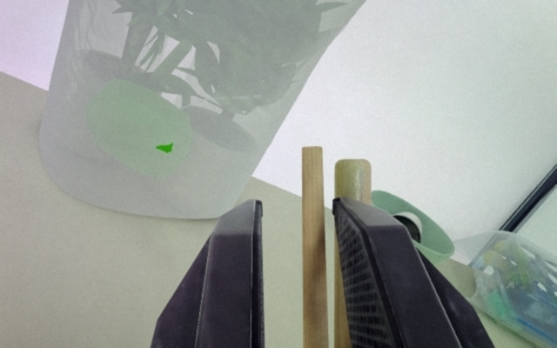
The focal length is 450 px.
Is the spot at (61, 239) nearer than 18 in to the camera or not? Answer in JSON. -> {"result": true}
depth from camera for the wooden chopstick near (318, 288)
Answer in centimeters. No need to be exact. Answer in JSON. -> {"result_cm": 10}
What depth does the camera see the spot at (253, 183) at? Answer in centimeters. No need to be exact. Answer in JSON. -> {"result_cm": 61}
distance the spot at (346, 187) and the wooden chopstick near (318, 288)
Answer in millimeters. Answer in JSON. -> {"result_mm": 24}
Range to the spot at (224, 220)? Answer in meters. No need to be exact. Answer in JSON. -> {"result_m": 0.08}
